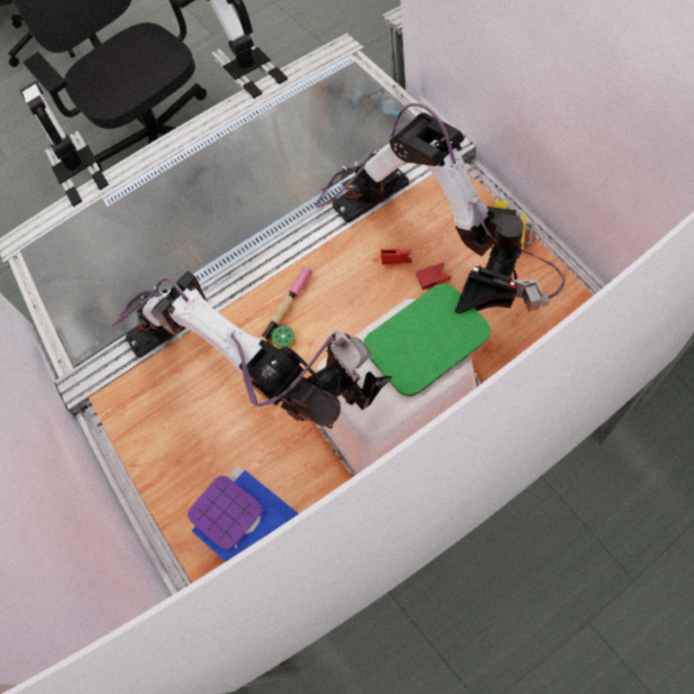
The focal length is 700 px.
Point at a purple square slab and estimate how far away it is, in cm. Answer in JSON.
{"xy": [218, 522], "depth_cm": 129.7}
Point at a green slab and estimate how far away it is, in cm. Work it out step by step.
Position in the image: (423, 348)
Edges: (381, 372), (459, 314)
Size in the image = √((459 - 381)² + (372 - 314)²) = 97 px
Real size ≈ 19.8 cm
Depth = focal length · real size / size in the image = 700 · 19.8 / 97 = 142.9 cm
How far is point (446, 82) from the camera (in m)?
1.784
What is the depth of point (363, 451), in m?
1.323
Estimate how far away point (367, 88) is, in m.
1.991
